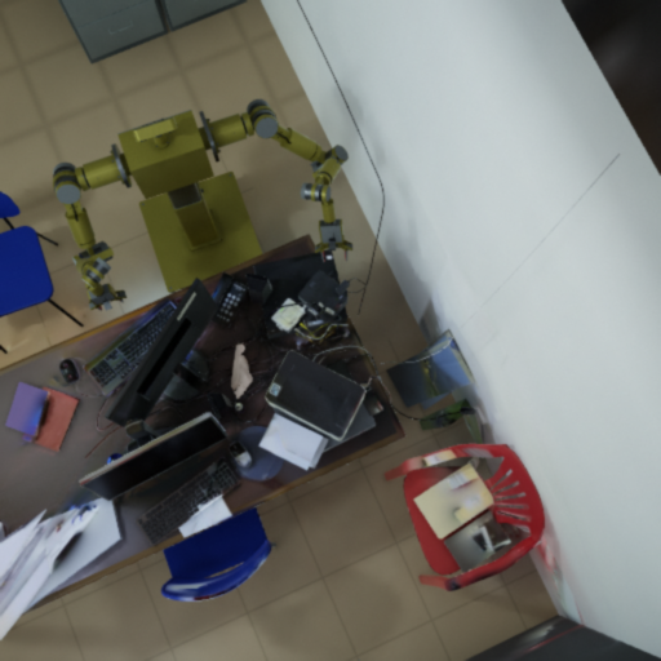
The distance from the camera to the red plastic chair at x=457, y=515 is 3.85 metres.
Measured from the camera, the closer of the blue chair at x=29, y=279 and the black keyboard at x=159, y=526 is the black keyboard.
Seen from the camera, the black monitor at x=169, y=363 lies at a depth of 3.43 metres.
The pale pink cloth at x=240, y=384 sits 3.69 metres from the camera.
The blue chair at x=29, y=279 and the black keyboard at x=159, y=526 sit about 1.38 metres from each other.
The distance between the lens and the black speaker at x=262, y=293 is 3.56 metres.
